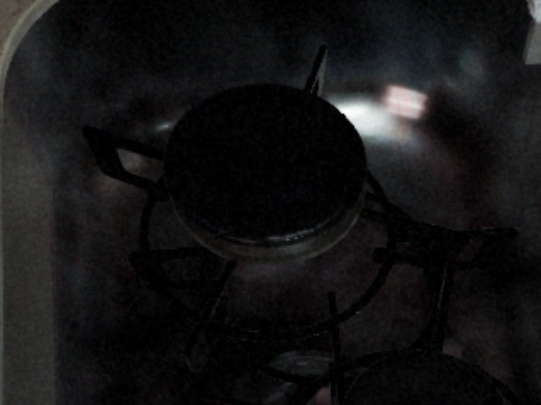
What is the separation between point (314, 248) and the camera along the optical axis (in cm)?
64.7

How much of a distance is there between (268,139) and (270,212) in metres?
0.046

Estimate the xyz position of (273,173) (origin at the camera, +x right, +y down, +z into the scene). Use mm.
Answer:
(2, -14, 656)

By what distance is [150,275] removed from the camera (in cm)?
69.2

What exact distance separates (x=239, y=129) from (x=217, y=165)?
25 mm

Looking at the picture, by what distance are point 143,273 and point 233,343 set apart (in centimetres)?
6.1

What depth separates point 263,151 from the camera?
0.664m

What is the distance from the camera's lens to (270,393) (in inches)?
28.34

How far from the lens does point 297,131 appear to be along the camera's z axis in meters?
0.673

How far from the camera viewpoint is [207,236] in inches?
25.48

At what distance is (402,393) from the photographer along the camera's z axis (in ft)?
1.945

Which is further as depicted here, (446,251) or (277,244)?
(446,251)

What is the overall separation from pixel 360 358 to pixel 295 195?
0.088 m

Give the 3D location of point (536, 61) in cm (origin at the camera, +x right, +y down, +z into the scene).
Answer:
(13.4, -7.1, 66.7)

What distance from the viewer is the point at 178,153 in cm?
66.1

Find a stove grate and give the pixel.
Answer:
[111, 160]

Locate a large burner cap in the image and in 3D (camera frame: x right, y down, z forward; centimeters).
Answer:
(233, 170), at (-1.8, -1.6, 65.8)
